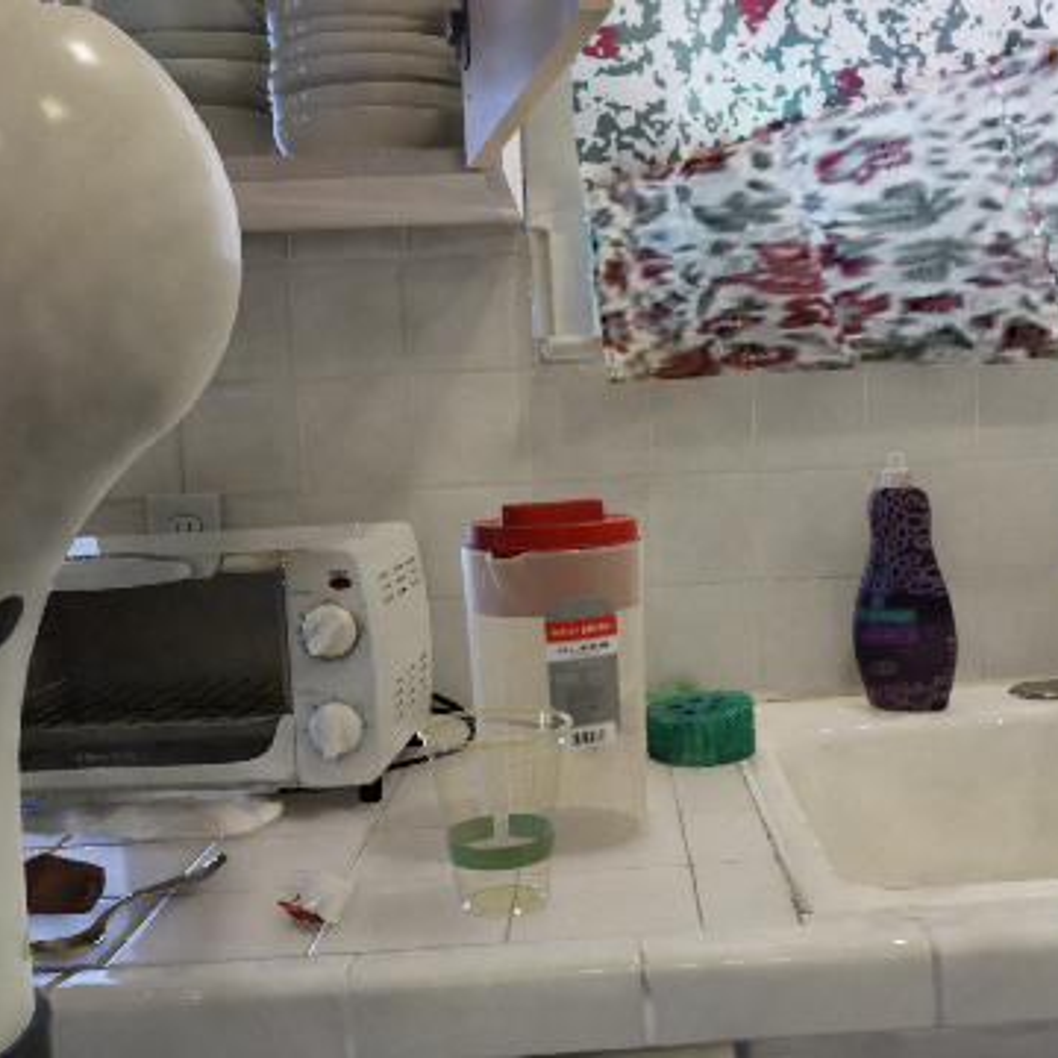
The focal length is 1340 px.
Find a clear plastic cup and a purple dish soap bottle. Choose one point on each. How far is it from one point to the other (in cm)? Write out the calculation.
Clear plastic cup: pixel (483, 747), depth ≈ 75.5 cm
Purple dish soap bottle: pixel (915, 601), depth ≈ 123.0 cm
Difference in the image plane ≈ 33.4 cm
Depth difference = 123.0 − 75.5 = 47.5 cm
Straight-line distance = √(difference in the image plane² + depth difference²) = √(33.4² + 47.5²) = 58.1 cm
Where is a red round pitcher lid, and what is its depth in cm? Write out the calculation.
Pixel: (518, 527)
Edge pixels: (470, 535), (637, 517)
Span in the image = √((637 − 470)² + (535 − 517)²) = 168 px
Physical span ≈ 11.3 cm
Distance from the camera = focal length × physical span / span in the image = 1340 × 11.3 / 168 = 90.1 cm
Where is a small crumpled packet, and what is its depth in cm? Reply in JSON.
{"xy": [327, 903], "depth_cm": 80.0}
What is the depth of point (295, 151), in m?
1.103
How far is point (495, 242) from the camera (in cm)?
128.9
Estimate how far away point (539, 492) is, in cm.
131.3
